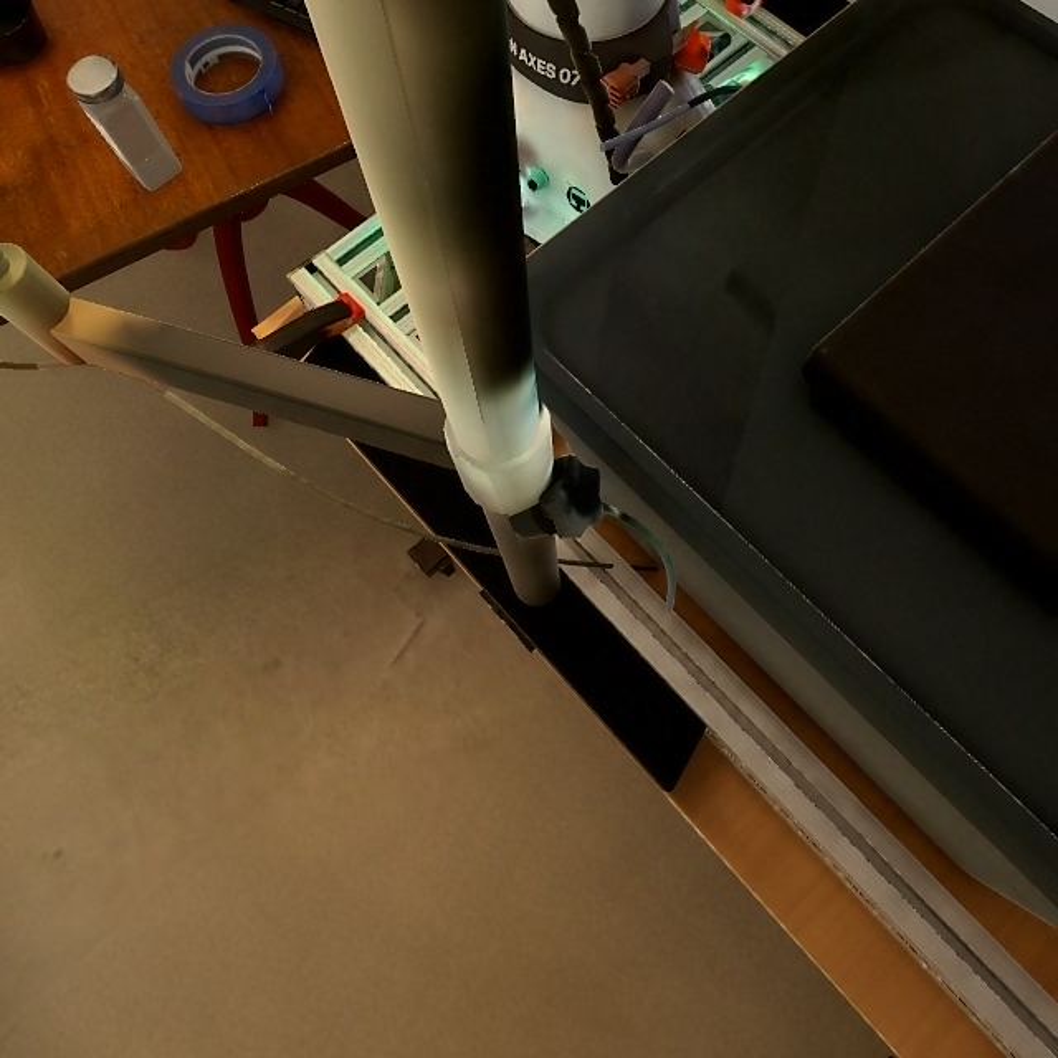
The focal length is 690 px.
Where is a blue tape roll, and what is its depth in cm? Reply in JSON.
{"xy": [197, 61], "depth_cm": 72.4}
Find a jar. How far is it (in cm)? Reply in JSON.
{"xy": [146, 146], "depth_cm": 65.6}
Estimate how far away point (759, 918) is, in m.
1.162
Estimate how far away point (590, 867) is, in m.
1.193
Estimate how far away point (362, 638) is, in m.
1.320
